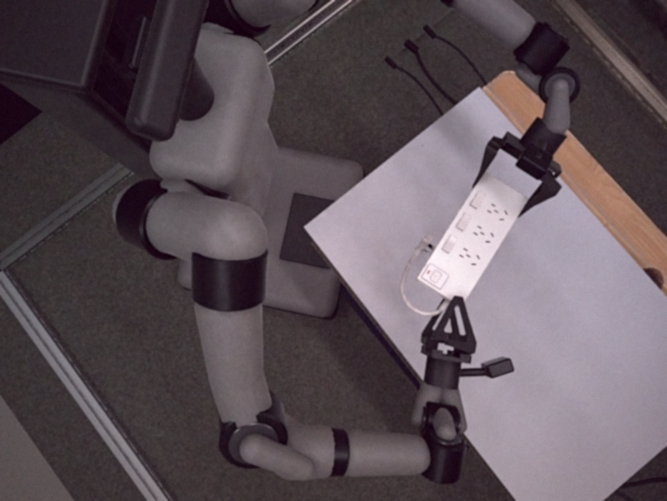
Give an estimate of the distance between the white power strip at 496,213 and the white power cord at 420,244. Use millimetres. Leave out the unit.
189
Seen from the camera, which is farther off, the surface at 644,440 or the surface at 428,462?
surface at 644,440
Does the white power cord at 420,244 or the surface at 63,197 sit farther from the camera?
surface at 63,197
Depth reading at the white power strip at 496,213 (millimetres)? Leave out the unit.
883
